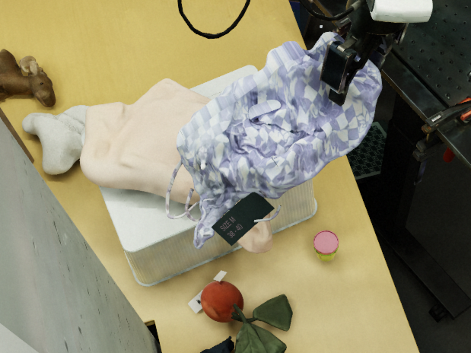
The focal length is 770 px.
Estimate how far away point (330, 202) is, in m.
1.522
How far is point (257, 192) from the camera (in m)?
1.077
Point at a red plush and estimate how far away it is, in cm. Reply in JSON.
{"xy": [215, 303], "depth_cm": 138.9}
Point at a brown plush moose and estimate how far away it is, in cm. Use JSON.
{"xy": [11, 74], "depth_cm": 166.0}
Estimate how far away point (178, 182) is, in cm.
130.7
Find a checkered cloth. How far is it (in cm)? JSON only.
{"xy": [270, 148], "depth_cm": 103.7}
